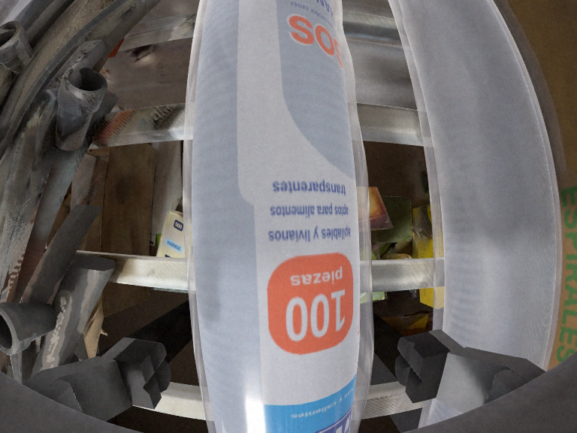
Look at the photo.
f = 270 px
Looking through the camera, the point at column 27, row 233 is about 11 centimeters away.
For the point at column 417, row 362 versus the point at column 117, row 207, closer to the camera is the point at column 417, row 362.
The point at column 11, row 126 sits 8 centimeters from the camera.
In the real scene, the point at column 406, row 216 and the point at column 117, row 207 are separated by 71 centimeters, point to point.
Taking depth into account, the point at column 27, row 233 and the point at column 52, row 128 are 7 centimeters apart.
